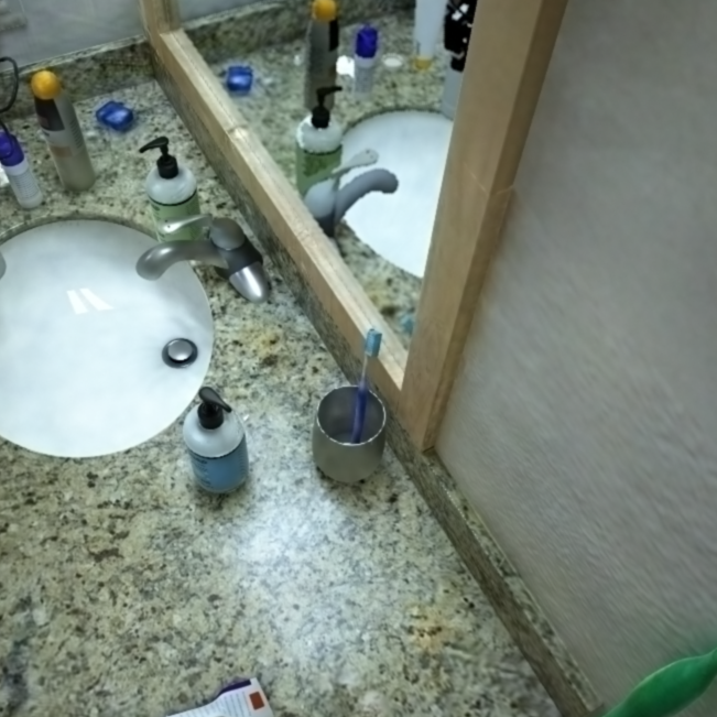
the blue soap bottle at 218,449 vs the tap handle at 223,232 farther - The tap handle
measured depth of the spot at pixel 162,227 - 1.01 m
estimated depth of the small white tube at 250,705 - 0.81 m
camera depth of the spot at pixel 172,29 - 1.21 m
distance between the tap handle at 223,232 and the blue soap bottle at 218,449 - 0.34 m
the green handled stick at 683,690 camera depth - 0.56 m
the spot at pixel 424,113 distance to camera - 0.64 m
